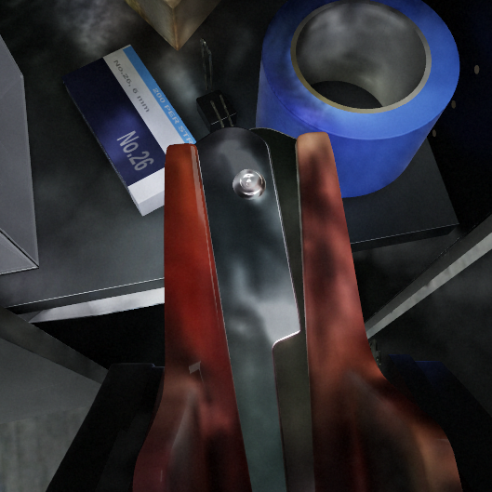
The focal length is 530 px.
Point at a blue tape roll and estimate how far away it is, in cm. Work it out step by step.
Location: (365, 17)
Endpoints: (268, 23), (429, 131)
Apparent size = √((429 - 268)² + (131 - 23)²) = 194 px
Real size ≈ 11.1 cm
Distance = focal length · real size / apparent size = 530 · 11.1 / 194 = 30.3 cm
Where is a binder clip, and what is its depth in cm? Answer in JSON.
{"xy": [209, 108], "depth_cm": 35.8}
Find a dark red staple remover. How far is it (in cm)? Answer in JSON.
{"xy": [254, 347], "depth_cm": 5.9}
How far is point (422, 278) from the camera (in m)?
0.439
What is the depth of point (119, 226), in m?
0.343
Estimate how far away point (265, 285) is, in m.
0.062
